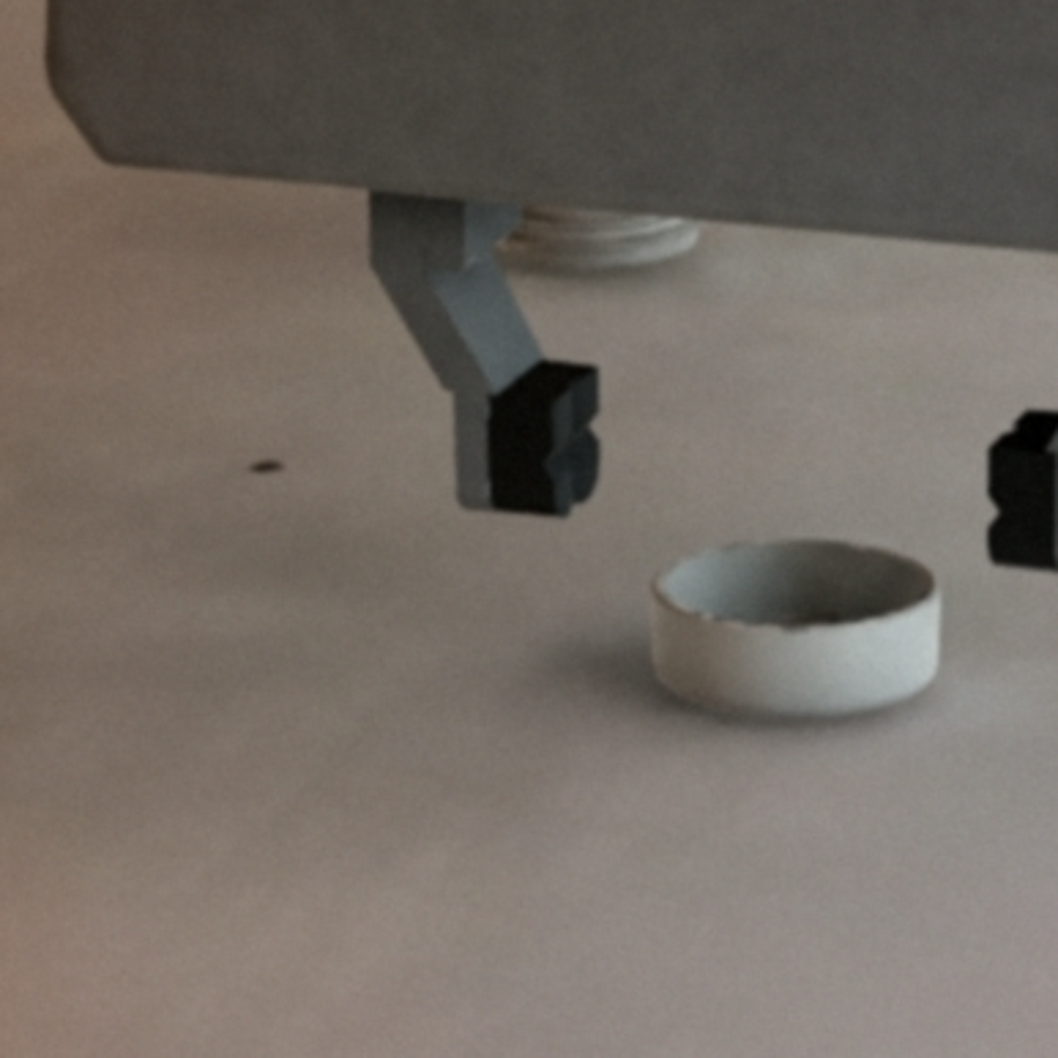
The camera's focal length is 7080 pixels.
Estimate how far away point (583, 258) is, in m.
1.137
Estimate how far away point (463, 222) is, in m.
0.939
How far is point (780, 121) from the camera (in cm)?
91.0
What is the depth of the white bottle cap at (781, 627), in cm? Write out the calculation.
Physical span ≈ 3.8 cm
Edge pixels: (654, 627), (937, 627)
Span in the image = 937 - 654 = 283 px
Depth = focal length * physical span / span in the image = 7080 * 3.8 / 283 = 95.1 cm
